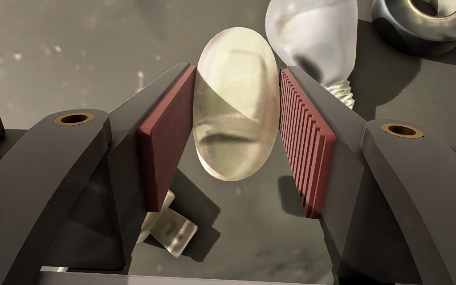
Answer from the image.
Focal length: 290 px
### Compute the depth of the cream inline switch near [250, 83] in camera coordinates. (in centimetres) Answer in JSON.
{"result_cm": 10.9}

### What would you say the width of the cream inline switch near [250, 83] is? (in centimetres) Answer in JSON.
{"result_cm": 3.3}

